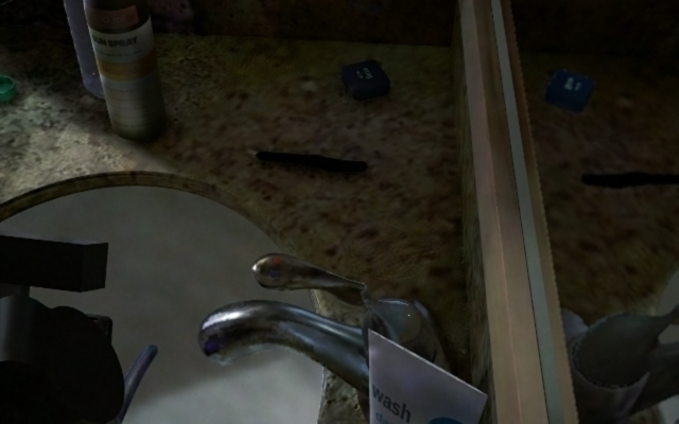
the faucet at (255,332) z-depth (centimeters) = 50.2
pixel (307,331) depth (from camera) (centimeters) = 50.6
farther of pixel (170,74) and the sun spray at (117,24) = pixel (170,74)
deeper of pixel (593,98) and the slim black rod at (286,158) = slim black rod at (286,158)
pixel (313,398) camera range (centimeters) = 72.5
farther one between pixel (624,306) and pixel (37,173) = pixel (37,173)
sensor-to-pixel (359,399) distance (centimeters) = 55.4
